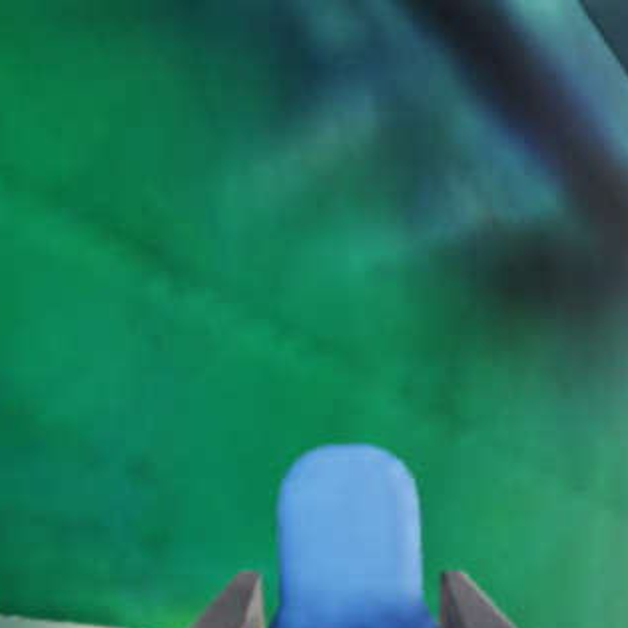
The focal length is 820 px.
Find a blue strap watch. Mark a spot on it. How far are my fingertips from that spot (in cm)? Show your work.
Where the fingertips would meet: pixel (350, 605), depth ≈ 11.7 cm
Blue strap watch: pixel (329, 547), depth ≈ 10.6 cm
Ahead = object depth − fingertip depth = 10.6 − 11.7 = -1.1 cm
Right of the fingertips ≈ -0.3 cm
Down from the fingertips ≈ -1.0 cm
Distance = √(ahead² + right² + down²) = √((-1.1)² + (-0.3)² + (-1.0)²) = 1.5 cm
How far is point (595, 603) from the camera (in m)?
0.462
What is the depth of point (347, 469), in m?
0.107
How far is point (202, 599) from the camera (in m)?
0.256
